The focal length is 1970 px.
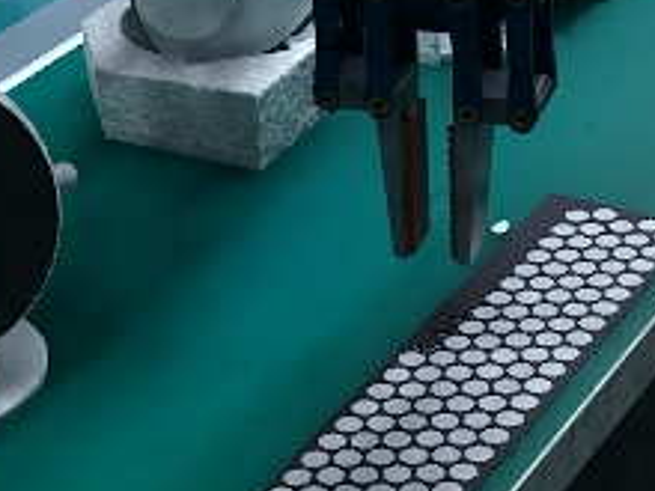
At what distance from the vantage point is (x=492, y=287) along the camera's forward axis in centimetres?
75.4

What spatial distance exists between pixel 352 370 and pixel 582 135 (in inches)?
7.81

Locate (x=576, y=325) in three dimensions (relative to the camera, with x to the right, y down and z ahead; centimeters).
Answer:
(9.2, 3.0, 72.8)

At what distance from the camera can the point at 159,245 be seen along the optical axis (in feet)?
2.623

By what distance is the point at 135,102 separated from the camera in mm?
860

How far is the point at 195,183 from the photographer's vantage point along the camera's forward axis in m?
0.842

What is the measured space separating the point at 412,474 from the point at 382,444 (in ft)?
0.065

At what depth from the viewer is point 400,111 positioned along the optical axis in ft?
2.214

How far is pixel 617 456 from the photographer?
1848 millimetres

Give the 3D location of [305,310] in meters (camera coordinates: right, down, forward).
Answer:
(-0.008, 0.025, 0.751)

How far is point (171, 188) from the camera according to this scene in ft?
2.752

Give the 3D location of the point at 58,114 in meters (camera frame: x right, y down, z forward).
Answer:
(-0.123, -0.060, 0.905)

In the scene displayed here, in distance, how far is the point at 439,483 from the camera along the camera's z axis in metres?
0.653

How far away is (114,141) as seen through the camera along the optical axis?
2.884ft
